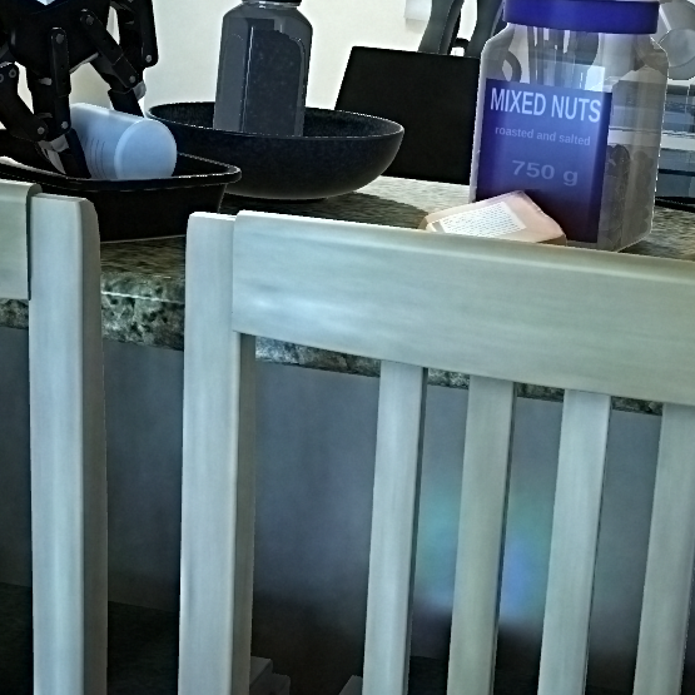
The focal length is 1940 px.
| camera-to-translucent bottle located at (271, 85) distance (m) | 1.40 |
| less depth (the surface at (267, 549) vs the wooden chair located at (595, 339)) | wooden chair located at (595, 339) |
| farther from lens, the surface at (137, 452) or the surface at (336, 174) | surface at (137, 452) |
| depth of the surface at (522, 482) (m) | 1.52 |
| the surface at (329, 132) camera depth (m) | 1.51 |
| camera range to the surface at (403, 148) (m) | 1.65 |
